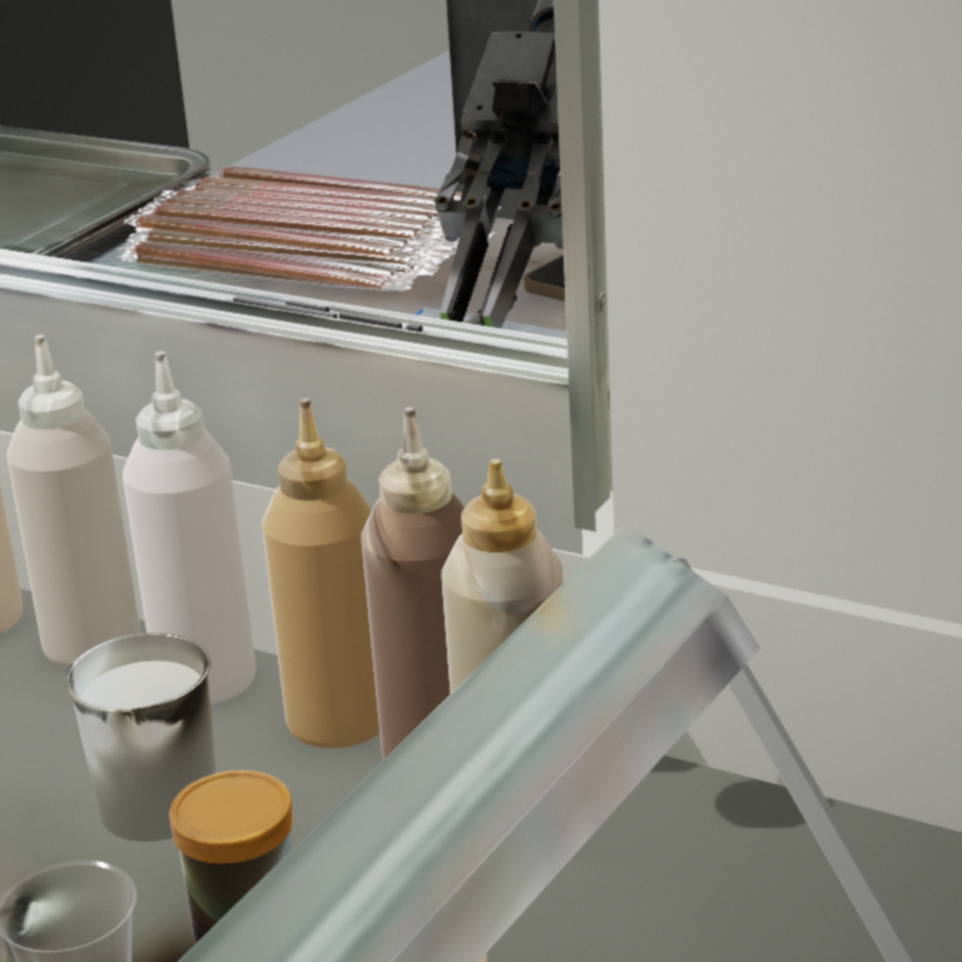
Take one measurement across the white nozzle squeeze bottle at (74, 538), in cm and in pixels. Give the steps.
True size ~ 5.5 cm
Edges: (23, 547), (125, 530)
Size in pixels = sqrt((125 - 23)**2 + (547 - 530)**2) = 103 px
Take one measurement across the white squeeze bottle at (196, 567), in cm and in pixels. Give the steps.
True size ~ 5.6 cm
Edges: (138, 575), (242, 561)
Size in pixels = sqrt((242 - 138)**2 + (575 - 561)**2) = 105 px
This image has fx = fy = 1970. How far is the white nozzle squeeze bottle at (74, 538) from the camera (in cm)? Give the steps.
Depth = focal length * true size / size in pixels = 1970 * 5.5 / 103 = 105.2 cm
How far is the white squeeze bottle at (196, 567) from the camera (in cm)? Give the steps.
Depth = focal length * true size / size in pixels = 1970 * 5.6 / 105 = 105.1 cm
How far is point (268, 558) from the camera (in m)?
0.989
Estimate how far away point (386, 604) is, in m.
0.946
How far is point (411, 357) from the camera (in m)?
0.978
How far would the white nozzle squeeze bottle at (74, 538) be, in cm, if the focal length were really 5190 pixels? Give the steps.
Depth = focal length * true size / size in pixels = 5190 * 5.5 / 103 = 277.1 cm
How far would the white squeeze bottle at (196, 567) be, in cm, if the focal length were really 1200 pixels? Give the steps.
Depth = focal length * true size / size in pixels = 1200 * 5.6 / 105 = 64.0 cm
